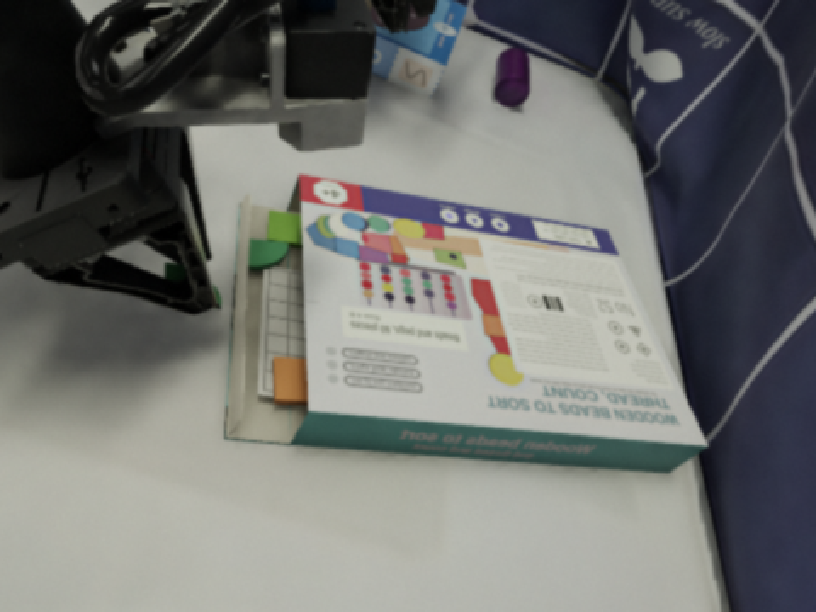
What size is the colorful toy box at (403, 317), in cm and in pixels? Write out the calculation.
True size ≈ 25.3 cm
Edge pixels: (233, 305), (657, 336)
Size in pixels = √((657 − 233)² + (336 − 305)²) = 425 px
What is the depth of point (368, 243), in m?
0.369
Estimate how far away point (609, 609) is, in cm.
30.4
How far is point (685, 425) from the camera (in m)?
0.348
